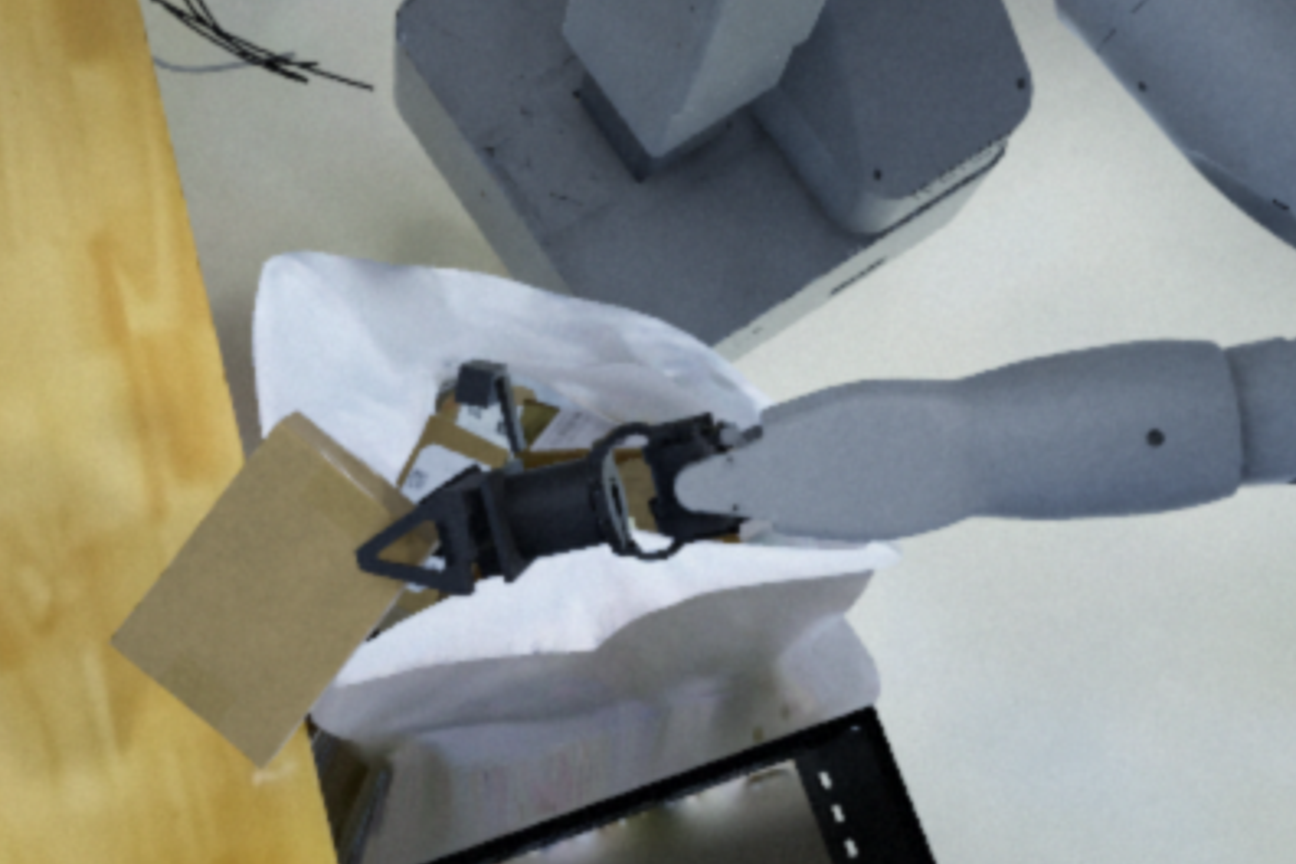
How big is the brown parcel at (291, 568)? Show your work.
True span ~ 19.5 cm
Edges: (186, 704), (370, 468)
Apparent span = sqrt((370 - 186)**2 + (704 - 468)**2) = 299 px
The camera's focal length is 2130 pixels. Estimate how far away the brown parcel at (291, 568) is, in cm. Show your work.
Distance from the camera = focal length * true span / apparent span = 2130 * 19.5 / 299 = 138.9 cm
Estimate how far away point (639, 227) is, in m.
2.23
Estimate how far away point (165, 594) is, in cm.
138.2
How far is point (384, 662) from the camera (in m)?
1.49
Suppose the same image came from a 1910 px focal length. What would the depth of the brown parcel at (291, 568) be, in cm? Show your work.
Distance from the camera = focal length * true span / apparent span = 1910 * 19.5 / 299 = 124.6 cm
